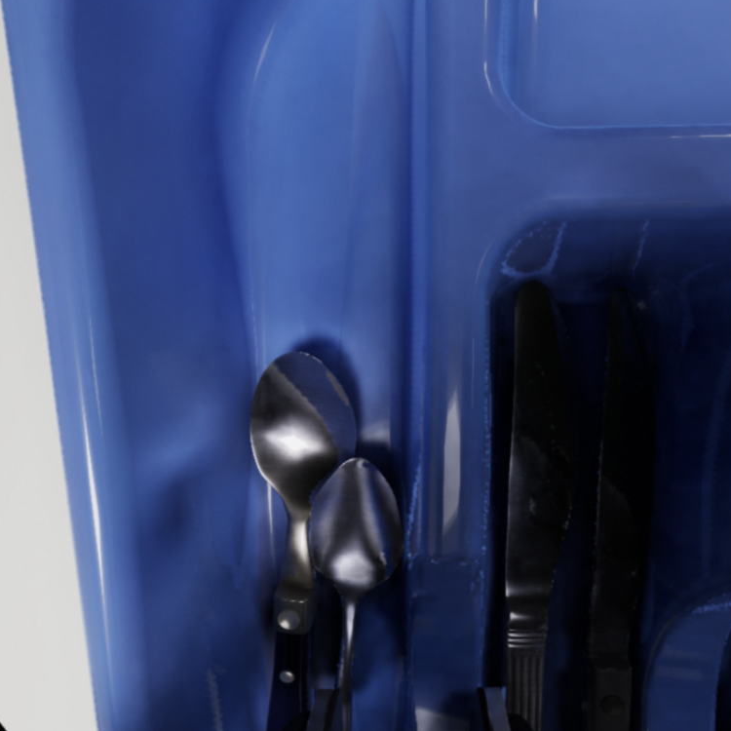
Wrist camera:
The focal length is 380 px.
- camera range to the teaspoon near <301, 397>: 107 mm
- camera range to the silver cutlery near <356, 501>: 106 mm
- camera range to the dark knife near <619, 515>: 92 mm
